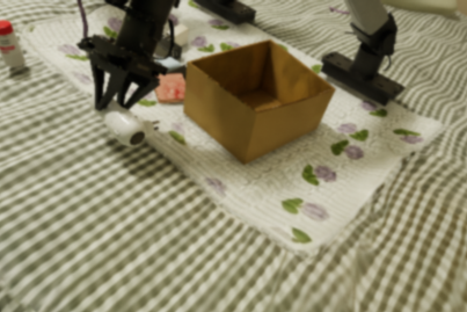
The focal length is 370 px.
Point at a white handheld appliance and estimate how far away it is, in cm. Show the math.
Position in the image: (119, 116)
Edges: (91, 108), (148, 136)
Span in the image = √((148 - 91)² + (136 - 108)²) = 64 px
Actual span ≈ 9.9 cm
Distance from the camera = focal length · actual span / span in the image = 370 · 9.9 / 64 = 57.2 cm
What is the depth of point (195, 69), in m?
0.66
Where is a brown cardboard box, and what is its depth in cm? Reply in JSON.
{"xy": [282, 89], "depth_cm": 81.1}
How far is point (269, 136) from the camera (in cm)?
65.8
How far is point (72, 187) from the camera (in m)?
0.52
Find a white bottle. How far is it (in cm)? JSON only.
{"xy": [6, 49], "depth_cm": 68.0}
